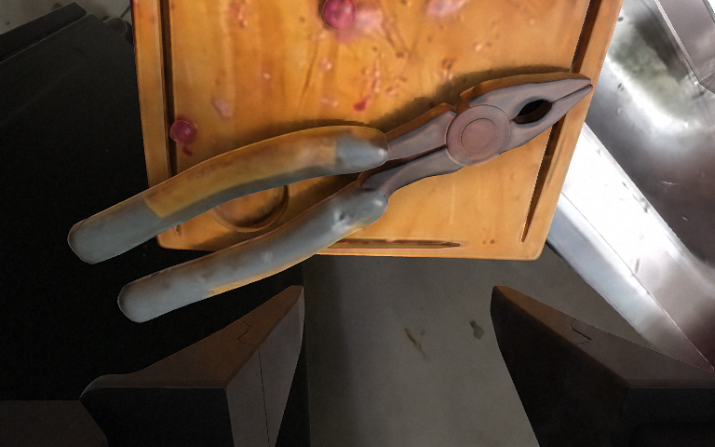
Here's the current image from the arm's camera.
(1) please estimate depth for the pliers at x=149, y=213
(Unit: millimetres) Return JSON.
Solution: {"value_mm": 218}
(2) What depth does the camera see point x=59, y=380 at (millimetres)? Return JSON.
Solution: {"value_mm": 397}
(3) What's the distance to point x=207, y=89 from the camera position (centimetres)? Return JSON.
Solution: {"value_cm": 21.3}
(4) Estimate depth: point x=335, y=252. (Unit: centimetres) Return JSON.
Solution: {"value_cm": 25.6}
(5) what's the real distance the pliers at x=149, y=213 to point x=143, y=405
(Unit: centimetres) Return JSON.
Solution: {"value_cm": 12.6}
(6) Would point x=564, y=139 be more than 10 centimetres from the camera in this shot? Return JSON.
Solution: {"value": true}
